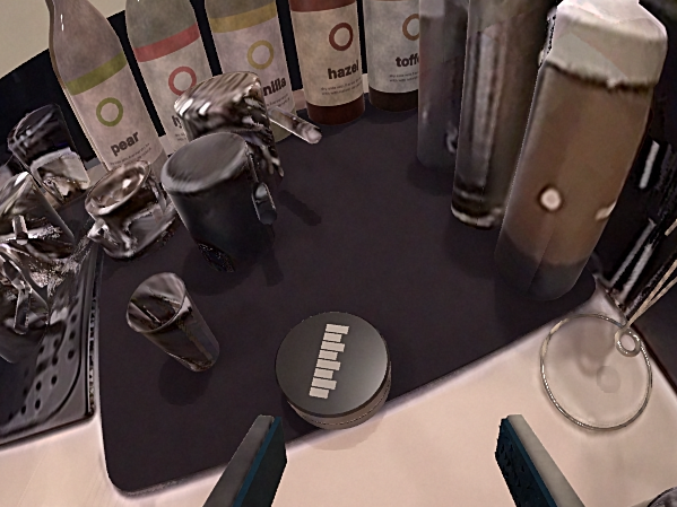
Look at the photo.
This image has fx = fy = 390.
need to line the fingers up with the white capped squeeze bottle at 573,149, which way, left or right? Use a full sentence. Relative to the gripper, the white capped squeeze bottle at 573,149 is on the right.
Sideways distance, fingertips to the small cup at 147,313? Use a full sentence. To line the gripper up with the small cup at 147,313, it needs to move 15.0 cm left.
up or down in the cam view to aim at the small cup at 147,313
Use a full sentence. To aim directly at the small cup at 147,313, the end effector must shift, in its own camera frame, up.
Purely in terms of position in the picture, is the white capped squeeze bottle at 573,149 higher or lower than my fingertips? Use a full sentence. The white capped squeeze bottle at 573,149 is higher in the picture.
